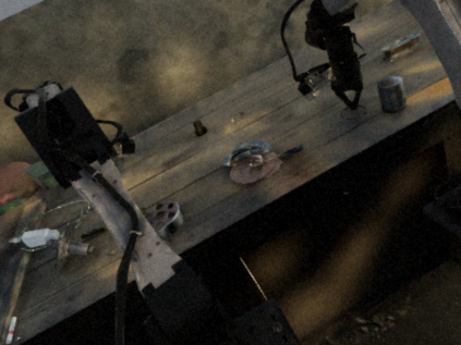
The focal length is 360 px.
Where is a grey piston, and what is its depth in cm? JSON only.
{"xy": [393, 93], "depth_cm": 78.9}
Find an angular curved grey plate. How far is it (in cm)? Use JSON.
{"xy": [255, 145], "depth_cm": 88.1}
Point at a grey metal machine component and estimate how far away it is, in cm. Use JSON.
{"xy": [64, 246], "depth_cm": 79.4}
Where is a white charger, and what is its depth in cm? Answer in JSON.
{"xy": [45, 236], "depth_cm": 88.0}
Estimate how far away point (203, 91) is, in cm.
206.3
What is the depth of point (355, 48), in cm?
120.2
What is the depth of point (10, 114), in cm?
179.9
